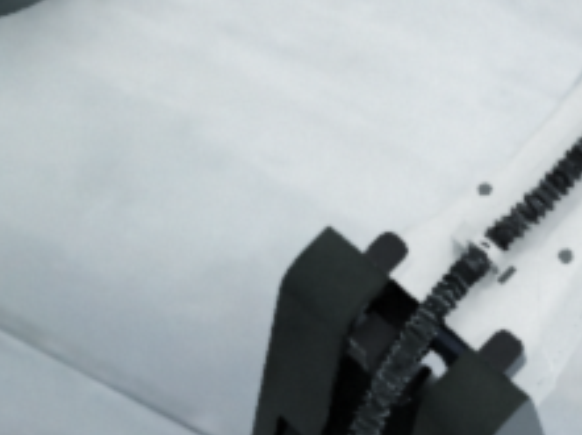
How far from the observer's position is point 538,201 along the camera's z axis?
830 millimetres

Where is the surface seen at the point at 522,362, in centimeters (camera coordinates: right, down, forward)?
(7.3, 4.6, 83.0)

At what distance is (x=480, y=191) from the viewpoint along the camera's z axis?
33.61 inches

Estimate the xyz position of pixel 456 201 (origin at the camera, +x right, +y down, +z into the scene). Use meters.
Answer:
(0.054, -0.005, 0.855)

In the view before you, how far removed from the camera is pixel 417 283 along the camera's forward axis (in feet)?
2.77

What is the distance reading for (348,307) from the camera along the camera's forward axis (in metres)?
0.84

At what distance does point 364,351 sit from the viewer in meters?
0.85

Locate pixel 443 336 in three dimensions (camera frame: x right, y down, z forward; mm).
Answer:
(49, 38, 837)

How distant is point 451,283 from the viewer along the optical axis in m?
0.82

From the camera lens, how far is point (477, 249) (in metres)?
0.83

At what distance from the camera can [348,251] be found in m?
0.85

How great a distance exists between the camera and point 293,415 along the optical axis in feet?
2.91
